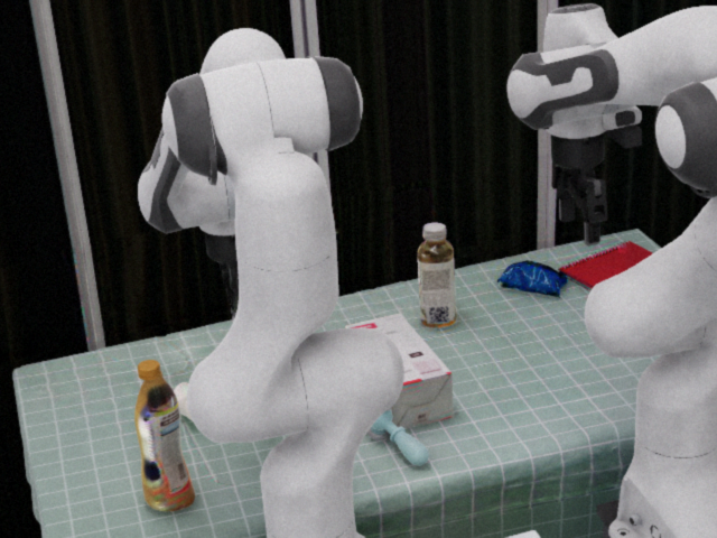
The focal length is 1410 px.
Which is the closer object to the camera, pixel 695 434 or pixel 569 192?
pixel 695 434

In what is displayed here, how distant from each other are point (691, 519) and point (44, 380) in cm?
111.6

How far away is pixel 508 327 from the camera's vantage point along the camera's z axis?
2421 mm

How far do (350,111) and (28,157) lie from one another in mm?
1091

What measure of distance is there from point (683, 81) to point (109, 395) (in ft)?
3.769

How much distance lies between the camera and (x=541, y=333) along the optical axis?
2.396m

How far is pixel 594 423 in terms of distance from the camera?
7.039ft

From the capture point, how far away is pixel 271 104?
149.5cm

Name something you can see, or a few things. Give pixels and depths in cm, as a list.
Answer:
- light blue handled toy [412,455]: 206.0 cm
- blue plastic packet [536,271]: 254.6 cm
- orange drink bottle [155,447]: 196.9 cm

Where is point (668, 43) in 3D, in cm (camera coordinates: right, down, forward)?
(34.4, -25.1, 156.5)

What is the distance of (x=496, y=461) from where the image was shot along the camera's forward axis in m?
2.074

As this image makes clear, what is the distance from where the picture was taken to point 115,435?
219.8 centimetres

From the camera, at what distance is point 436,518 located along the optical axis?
6.734 ft

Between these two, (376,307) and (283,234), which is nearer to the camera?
(283,234)

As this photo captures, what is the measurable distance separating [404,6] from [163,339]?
0.745 metres

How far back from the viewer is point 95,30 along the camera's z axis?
2.423 metres

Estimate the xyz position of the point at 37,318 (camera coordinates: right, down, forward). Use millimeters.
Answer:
(-587, 91, 2576)

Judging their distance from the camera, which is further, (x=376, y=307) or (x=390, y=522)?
(x=376, y=307)
